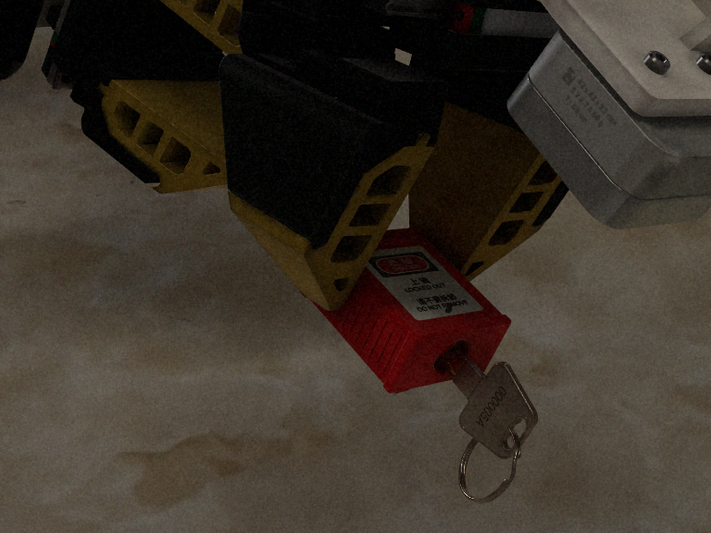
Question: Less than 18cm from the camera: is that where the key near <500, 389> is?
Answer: No.

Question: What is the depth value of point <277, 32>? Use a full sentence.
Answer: The estimated depth of point <277, 32> from the camera is 32.5cm.

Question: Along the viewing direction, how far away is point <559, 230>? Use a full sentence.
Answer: The camera is separated from point <559, 230> by 54.0cm.

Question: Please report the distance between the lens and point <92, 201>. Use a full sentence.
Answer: Point <92, 201> has a depth from the camera of 53.7cm.

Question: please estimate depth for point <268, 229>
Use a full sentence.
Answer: The distance between the lens and point <268, 229> is 31.6cm.

